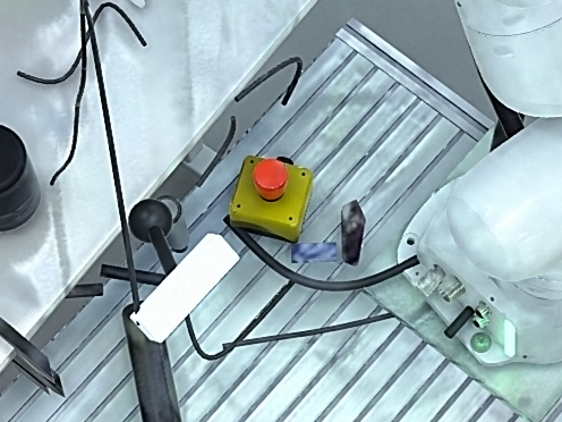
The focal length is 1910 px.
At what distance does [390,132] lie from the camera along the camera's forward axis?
2.09 metres

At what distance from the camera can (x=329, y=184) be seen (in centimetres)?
205.9

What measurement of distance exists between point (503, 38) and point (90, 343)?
2.179 feet

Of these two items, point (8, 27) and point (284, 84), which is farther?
point (284, 84)

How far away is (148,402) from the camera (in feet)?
6.32

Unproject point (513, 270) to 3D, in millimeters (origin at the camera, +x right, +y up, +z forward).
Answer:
(197, -50, 1623)

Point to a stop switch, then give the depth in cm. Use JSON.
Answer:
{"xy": [272, 196], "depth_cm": 197.4}

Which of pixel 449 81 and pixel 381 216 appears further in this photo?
pixel 449 81

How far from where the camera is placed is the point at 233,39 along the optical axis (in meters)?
2.01

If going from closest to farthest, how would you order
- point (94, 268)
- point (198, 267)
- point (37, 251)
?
point (198, 267), point (37, 251), point (94, 268)

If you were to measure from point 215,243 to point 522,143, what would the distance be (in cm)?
46.4

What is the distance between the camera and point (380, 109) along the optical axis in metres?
2.09

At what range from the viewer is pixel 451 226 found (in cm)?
164.8

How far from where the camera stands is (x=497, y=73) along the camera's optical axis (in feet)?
5.10

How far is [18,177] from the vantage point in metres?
1.85

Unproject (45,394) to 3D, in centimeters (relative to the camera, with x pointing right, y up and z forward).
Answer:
(-24.3, -18.9, 197.5)

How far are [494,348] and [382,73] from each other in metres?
0.35

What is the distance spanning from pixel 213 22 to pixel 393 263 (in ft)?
1.04
